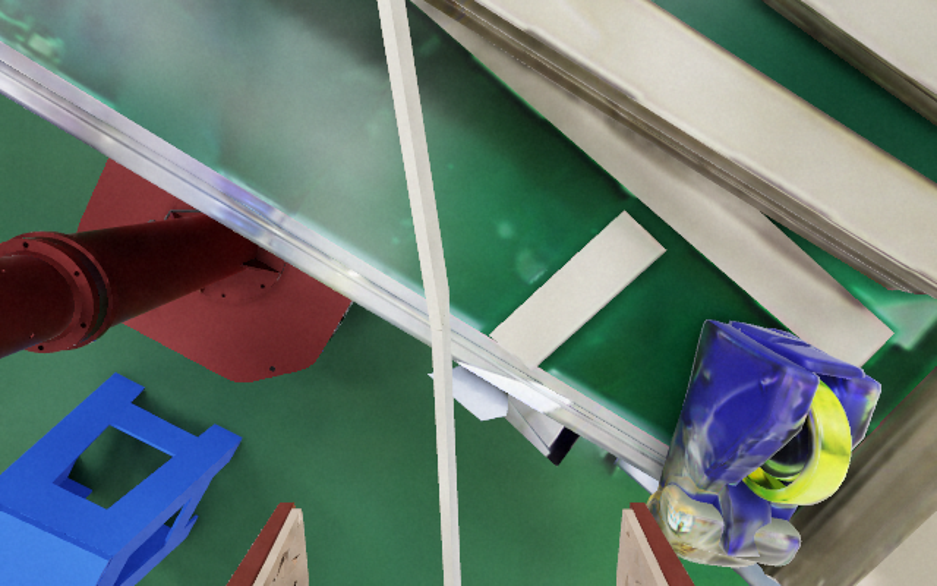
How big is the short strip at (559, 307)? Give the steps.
Actual span ≈ 14.5 cm
Endpoints: (510, 352), (645, 230)
Apparent span = √((645 − 510)² + (352 − 230)²) = 182 px
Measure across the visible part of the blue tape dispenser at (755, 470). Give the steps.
Actual span ≈ 18.9 cm
Endpoints: (725, 566), (798, 338)
Apparent span = √((798 − 725)² + (566 − 338)²) = 239 px
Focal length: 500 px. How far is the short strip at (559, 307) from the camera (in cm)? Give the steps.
Distance = focal length × actual span / apparent span = 500 × 14.5 / 182 = 39.8 cm
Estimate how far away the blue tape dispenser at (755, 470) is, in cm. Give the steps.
Distance = focal length × actual span / apparent span = 500 × 18.9 / 239 = 39.5 cm
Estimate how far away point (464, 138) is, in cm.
37.6
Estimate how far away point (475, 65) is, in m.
0.364
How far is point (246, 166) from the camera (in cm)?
37.8
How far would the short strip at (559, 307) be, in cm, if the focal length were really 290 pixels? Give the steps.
Distance = focal length × actual span / apparent span = 290 × 14.5 / 182 = 23.1 cm
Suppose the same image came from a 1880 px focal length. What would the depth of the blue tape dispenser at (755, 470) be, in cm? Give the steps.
Distance = focal length × actual span / apparent span = 1880 × 18.9 / 239 = 148.7 cm
